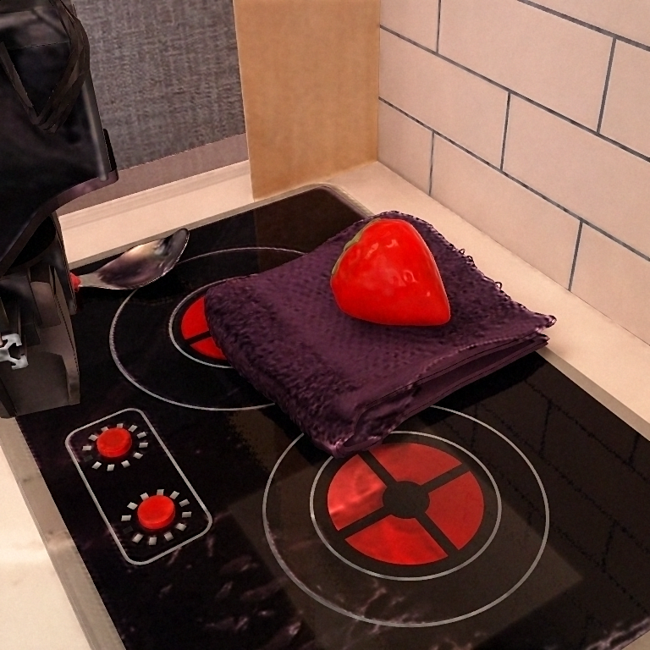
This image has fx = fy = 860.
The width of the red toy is 4.0 centimeters.
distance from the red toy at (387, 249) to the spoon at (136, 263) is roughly 13.3 centimeters
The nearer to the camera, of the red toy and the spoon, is the red toy.
